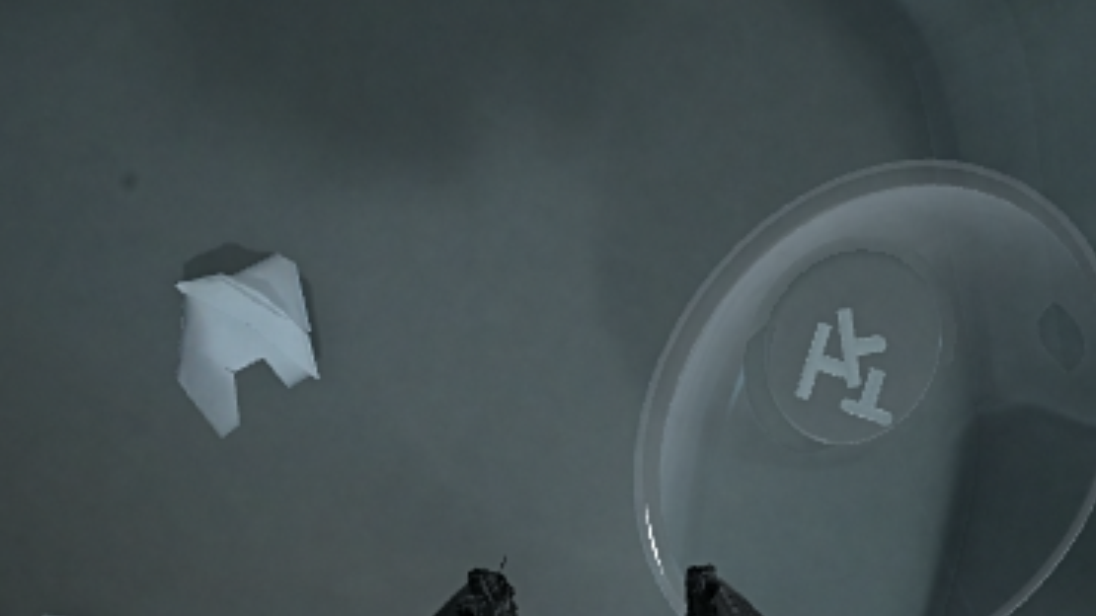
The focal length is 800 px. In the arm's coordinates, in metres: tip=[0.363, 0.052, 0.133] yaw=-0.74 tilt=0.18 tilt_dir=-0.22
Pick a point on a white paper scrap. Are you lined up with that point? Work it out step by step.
White paper scrap: at (244, 327)
Spot straight below the gripper: (535, 372)
Offset right in the image ≈ -0.062 m
Offset up in the image ≈ 0.014 m
Image right, in the arm's axes = (cos(yaw), sin(yaw)) = (cos(-0.74), sin(-0.74)) = (0.738, -0.674)
Image up, in the arm's axes = (-sin(yaw), cos(yaw)) = (0.674, 0.738)
Move = offset right × image right + offset up × image up = -0.062 × (0.738, -0.674) + 0.014 × (0.674, 0.738) = (-0.036, 0.052) m
Target = tip + move = (0.363, 0.052) + (-0.036, 0.052) = (0.327, 0.104) m
Length of the move = √((-0.036)² + 0.052²) = 0.063 m
Lined up (within 0.02 m)? 0.063 ≥ 0.02, so no
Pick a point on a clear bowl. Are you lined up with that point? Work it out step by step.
Clear bowl: at (907, 537)
Spot straight below the gripper: (535, 372)
Offset right in the image ≈ 0.088 m
Offset up in the image ≈ -0.039 m
Image right, in the arm's axes = (cos(yaw), sin(yaw)) = (cos(-0.74), sin(-0.74)) = (0.738, -0.674)
Image up, in the arm's axes = (-sin(yaw), cos(yaw)) = (0.674, 0.738)
Move = offset right × image right + offset up × image up = 0.088 × (0.738, -0.674) + (-0.039) × (0.674, 0.738) = (0.039, -0.088) m
Target = tip + move = (0.363, 0.052) + (0.039, -0.088) = (0.402, -0.036) m
Length of the move = √(0.039² + (-0.088)²) = 0.096 m
Lined up (within 0.02 m)? 0.096 ≥ 0.02, so no
